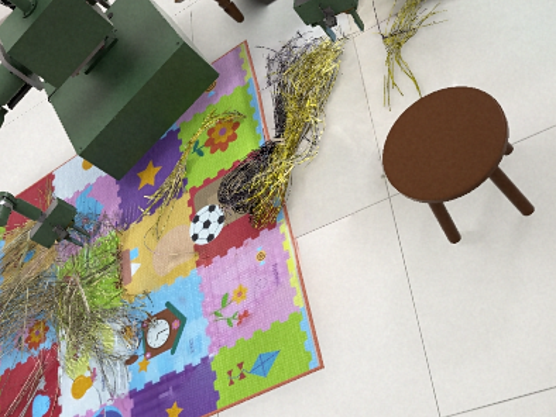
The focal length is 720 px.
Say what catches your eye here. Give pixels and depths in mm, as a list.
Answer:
- foam play mat (247, 292): 2038 mm

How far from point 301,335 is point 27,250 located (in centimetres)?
132.8

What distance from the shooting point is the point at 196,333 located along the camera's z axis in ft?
6.813

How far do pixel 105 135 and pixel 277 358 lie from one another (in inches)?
38.55

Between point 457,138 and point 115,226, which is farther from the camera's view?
point 115,226

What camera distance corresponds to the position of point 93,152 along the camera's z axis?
2.391 metres

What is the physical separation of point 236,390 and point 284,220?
501 mm

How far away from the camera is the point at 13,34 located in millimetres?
2188

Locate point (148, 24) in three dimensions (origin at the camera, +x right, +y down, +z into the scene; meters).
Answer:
(-0.435, -0.619, 2.466)

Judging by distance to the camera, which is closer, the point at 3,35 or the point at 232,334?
the point at 232,334

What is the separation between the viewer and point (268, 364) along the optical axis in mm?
1890

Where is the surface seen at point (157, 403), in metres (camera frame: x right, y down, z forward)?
(-0.347, 0.561, 2.043)

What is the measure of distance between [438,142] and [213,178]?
3.028 ft

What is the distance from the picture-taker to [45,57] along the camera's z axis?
2226mm

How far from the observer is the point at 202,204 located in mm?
2299

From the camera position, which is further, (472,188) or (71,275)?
(71,275)

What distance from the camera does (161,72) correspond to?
2.333 m

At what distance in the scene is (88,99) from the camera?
8.144 ft
